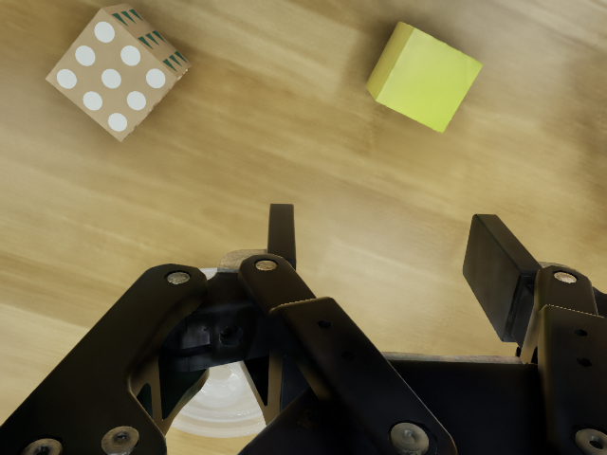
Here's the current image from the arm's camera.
lateral gap from the jaws to the yellow cube located at (438, 73): Right: 0.8 inches
lateral move to align with the small puzzle cube located at (135, 59): Left: 3.0 inches
the small puzzle cube located at (135, 59) vert. offset from the gripper's centerline, wrist cam: Up: 2.0 inches
forward TCP travel left to the small puzzle cube located at (135, 59): 0.8 inches
